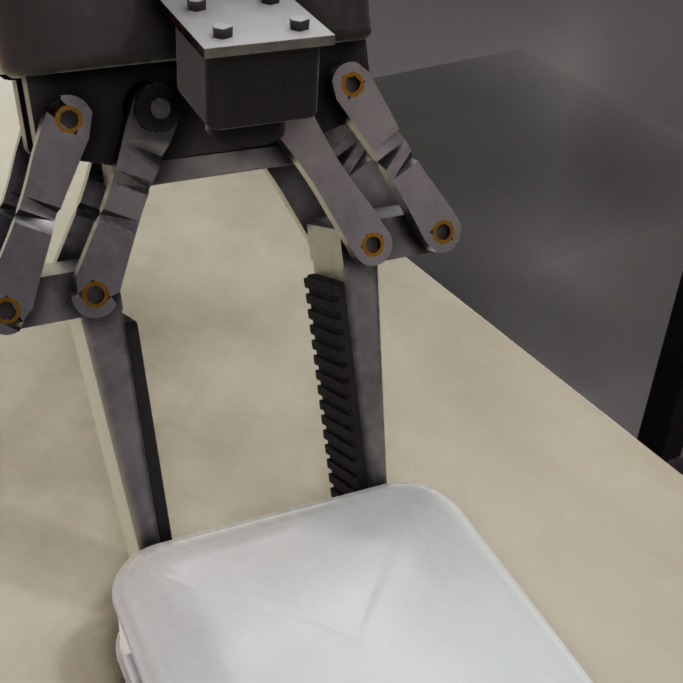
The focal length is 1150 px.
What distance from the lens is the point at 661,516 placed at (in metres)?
0.324

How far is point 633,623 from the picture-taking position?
0.291 meters

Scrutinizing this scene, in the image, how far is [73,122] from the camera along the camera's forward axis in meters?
0.248

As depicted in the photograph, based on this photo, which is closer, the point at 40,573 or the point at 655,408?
the point at 40,573

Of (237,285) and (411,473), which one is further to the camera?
(237,285)

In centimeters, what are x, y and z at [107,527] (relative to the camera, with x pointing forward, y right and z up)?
(30.8, -6.3, -5.0)

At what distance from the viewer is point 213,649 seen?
24.0 centimetres

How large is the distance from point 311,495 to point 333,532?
0.167ft

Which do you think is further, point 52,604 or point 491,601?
point 52,604

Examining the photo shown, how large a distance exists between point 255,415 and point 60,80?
5.25 inches

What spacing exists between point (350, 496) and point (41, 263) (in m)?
0.095

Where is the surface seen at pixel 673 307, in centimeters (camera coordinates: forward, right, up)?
(126.3, 36.6, 3.8)

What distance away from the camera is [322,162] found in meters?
0.271

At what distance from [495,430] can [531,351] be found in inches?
55.00

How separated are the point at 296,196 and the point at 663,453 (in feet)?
3.720

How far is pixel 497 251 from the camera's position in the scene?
1967mm

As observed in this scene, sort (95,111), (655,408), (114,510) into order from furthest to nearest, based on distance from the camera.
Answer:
(655,408)
(114,510)
(95,111)

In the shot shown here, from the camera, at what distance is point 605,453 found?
345 mm

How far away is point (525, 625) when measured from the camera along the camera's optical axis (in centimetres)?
25.2

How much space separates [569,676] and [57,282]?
0.459 ft

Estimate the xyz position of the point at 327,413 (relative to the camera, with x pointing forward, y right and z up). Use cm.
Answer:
(30.8, -0.4, -1.9)

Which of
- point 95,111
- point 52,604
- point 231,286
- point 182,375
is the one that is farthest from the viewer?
point 231,286

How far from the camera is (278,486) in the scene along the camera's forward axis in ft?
1.065
